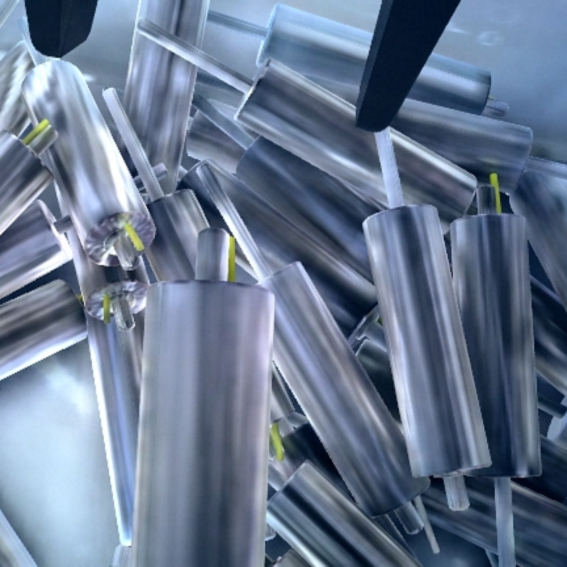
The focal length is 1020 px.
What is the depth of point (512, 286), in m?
0.194
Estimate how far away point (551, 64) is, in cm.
22.9
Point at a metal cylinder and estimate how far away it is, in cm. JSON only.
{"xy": [223, 323], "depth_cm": 10.7}
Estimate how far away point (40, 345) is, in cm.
21.6
